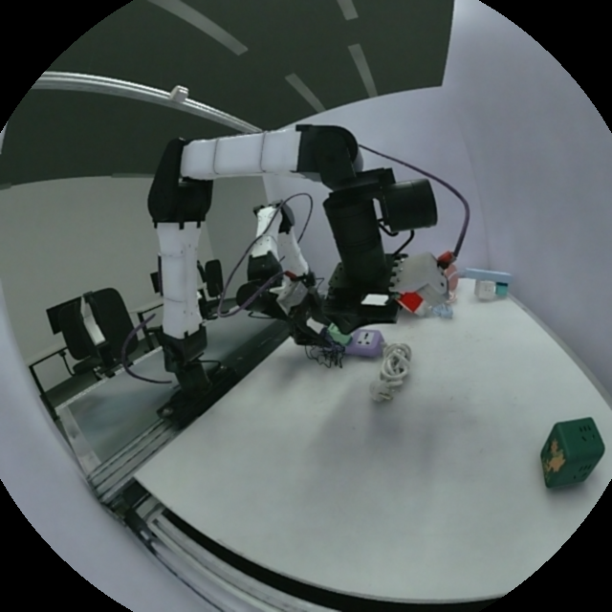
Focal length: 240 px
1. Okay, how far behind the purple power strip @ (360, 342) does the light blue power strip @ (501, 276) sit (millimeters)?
78
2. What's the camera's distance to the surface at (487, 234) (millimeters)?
814
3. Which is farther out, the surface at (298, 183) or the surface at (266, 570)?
surface at (298, 183)
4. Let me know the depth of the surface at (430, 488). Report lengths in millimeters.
183
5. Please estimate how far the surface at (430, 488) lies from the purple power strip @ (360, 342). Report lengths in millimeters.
349
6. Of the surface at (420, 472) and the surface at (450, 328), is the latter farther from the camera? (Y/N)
Y.
